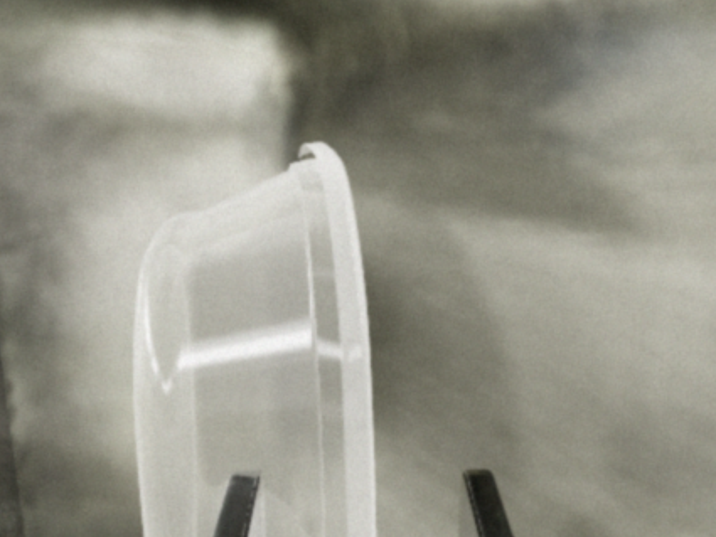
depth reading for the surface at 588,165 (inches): 5.6
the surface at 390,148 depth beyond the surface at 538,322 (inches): 1.9
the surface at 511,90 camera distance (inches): 6.2
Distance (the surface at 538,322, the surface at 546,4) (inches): 2.7
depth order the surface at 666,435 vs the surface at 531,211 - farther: surface at 531,211
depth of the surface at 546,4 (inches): 5.6
